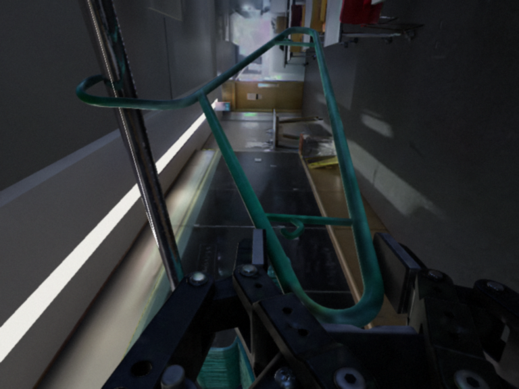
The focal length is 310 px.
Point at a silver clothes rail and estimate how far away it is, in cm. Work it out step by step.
Pixel: (144, 163)
Edges: (141, 199), (162, 193)
Span in pixels = sqrt((162 - 141)**2 + (199 - 193)**2) = 22 px
True span ~ 2.5 cm
Depth = focal length * true span / span in pixels = 310 * 2.5 / 22 = 35.2 cm
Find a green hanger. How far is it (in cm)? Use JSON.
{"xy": [360, 230], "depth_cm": 16.4}
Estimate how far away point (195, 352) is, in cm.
9.5
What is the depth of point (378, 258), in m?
0.15
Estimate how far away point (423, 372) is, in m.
0.08
